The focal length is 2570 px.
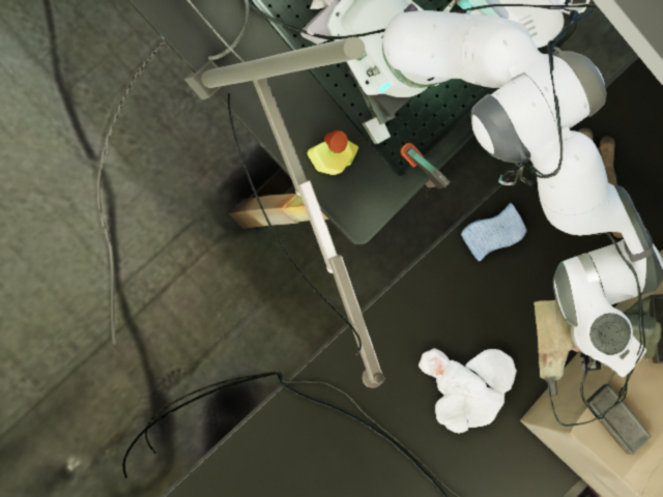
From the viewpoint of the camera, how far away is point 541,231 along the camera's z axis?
16.118ft

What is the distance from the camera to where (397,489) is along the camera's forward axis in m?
4.84

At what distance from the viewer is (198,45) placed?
15.122ft

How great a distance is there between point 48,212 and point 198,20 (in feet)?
3.07

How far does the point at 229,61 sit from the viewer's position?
462.4 cm

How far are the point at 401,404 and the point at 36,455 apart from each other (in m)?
0.95

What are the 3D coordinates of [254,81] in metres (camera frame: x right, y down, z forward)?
(-0.129, -0.279, 4.285)

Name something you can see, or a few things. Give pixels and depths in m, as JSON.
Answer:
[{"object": "light blue kitchen sponge", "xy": [486, 232], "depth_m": 4.865}, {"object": "emergency stop box", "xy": [330, 162], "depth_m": 4.618}, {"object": "grey block", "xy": [622, 424], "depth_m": 4.638}]

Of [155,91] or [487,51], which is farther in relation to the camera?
[155,91]

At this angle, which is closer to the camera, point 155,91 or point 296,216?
point 296,216

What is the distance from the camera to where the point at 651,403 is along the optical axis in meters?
4.68

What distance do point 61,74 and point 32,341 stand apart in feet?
1.86

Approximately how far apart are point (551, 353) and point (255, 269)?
1263 mm

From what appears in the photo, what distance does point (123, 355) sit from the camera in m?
5.45

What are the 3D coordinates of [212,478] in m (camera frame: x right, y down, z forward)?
(-0.219, 0.426, 4.750)

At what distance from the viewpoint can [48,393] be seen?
17.738 feet

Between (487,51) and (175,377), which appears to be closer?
(487,51)

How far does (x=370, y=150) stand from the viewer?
15.401 feet
